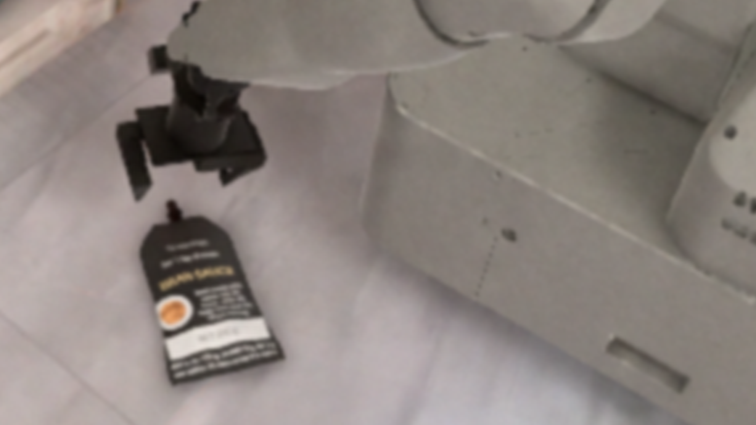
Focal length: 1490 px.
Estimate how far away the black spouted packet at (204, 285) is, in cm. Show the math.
Actual size ≈ 9.4 cm
Endpoints: (153, 298), (245, 276)
Size in the image = √((245 − 153)² + (298 − 276)²) = 95 px
Distance from the camera = focal length × actual size / size in the image = 1490 × 9.4 / 95 = 147.4 cm
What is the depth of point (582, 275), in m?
1.303
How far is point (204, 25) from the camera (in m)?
1.262
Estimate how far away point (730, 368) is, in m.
1.263
